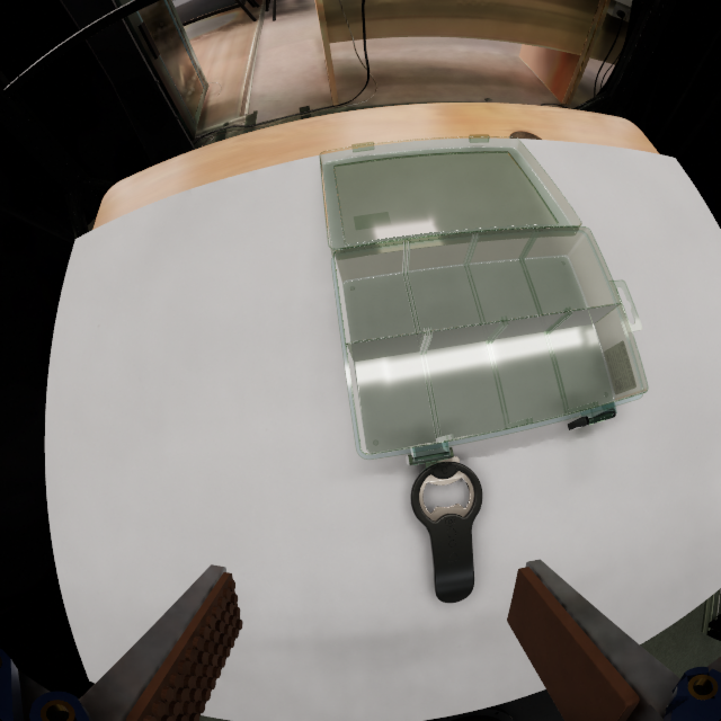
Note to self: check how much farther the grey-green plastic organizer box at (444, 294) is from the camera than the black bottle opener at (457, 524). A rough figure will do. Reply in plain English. Roughly 2 inches.
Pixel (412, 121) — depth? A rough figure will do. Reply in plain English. Approximately 13 inches.
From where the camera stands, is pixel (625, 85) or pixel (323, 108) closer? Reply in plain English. Pretty sure it's pixel (625, 85).
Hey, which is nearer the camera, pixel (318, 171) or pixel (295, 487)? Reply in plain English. Pixel (295, 487) is the nearer one.
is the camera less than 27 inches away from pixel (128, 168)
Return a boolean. False
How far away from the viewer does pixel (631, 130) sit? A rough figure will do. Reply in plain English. 13 inches.
